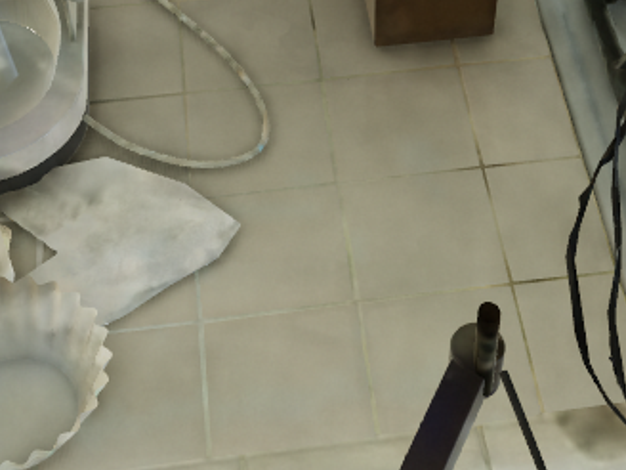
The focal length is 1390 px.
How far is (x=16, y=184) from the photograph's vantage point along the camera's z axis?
105.1cm

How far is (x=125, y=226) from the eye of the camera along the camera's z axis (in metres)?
1.03

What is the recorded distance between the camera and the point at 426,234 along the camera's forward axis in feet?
3.37

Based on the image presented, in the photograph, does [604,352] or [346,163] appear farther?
[346,163]

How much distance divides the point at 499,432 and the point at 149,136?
1.207 ft

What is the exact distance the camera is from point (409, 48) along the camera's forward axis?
1.15 metres

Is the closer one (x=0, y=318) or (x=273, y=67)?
(x=0, y=318)

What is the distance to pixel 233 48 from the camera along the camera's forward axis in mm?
1151

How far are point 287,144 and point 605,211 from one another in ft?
0.83

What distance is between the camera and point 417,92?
43.87 inches

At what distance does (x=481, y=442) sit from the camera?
36.21 inches

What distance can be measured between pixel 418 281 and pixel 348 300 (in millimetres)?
53

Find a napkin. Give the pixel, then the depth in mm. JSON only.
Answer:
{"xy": [117, 270], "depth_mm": 1005}

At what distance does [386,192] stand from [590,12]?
27.1cm

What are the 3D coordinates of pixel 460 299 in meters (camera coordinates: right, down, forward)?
(0.106, 0.046, 0.990)

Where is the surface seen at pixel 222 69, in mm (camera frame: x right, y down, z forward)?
(-74, -135, 1137)

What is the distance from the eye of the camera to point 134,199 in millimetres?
1043
